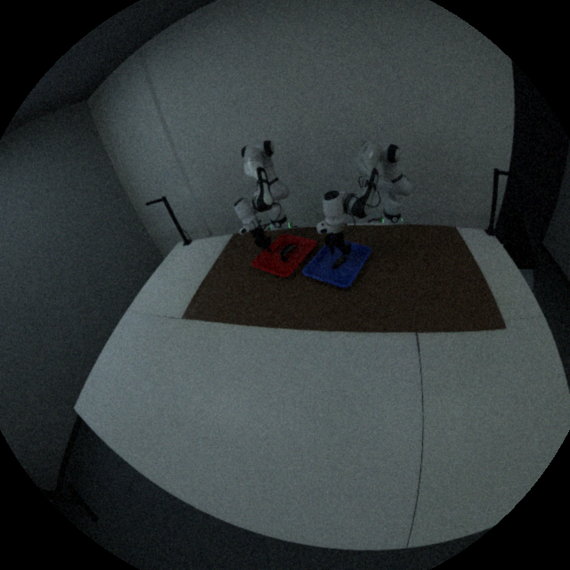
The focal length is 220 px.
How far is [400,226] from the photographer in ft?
4.020

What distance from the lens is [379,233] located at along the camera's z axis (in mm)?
1222

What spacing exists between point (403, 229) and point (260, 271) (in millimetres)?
908

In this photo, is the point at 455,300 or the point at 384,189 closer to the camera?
the point at 455,300

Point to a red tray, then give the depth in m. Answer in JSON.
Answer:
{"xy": [296, 257], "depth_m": 1.223}

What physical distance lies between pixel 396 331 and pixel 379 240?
2.008 ft

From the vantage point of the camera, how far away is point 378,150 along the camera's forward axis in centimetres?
84.1

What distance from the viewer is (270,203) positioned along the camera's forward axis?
1123 mm

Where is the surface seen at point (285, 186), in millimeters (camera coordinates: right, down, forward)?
(3, -662, 1381)

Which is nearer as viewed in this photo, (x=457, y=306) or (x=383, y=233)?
(x=457, y=306)

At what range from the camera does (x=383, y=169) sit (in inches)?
42.58

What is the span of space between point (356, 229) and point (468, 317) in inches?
33.16

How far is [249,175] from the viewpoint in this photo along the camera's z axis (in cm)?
114.0

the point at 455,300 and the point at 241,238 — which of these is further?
the point at 241,238

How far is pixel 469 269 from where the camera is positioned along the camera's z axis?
86.1 cm

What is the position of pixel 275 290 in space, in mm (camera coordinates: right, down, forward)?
(-46, 28, 1077)

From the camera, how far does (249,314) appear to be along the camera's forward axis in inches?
39.48

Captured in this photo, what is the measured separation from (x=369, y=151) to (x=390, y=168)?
0.290 meters
